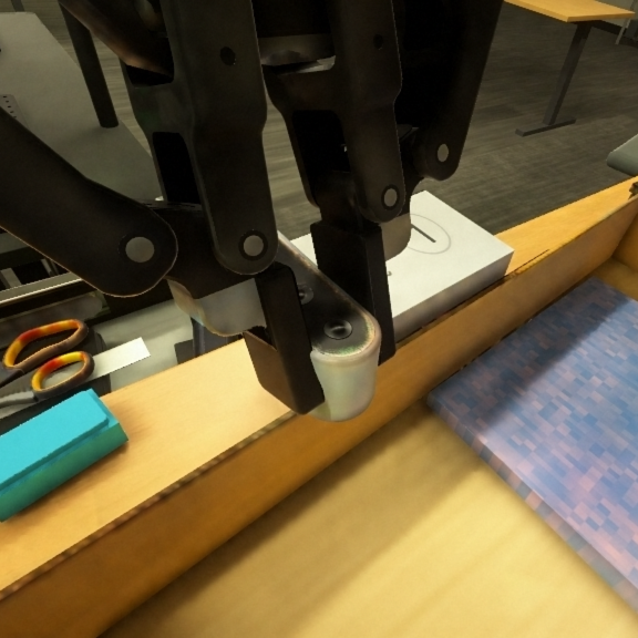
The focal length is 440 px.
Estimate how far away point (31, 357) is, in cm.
40.3
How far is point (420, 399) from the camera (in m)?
0.29
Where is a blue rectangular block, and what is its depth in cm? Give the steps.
Position in the image: (11, 473)
Opposite edges: (23, 424), (62, 483)
Apparent span = sqrt((62 - 23)**2 + (483 - 424)**2) = 71 px
True span ~ 3.7 cm
Depth = focal length * true span / apparent span = 440 * 3.7 / 71 = 22.9 cm
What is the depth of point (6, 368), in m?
0.40
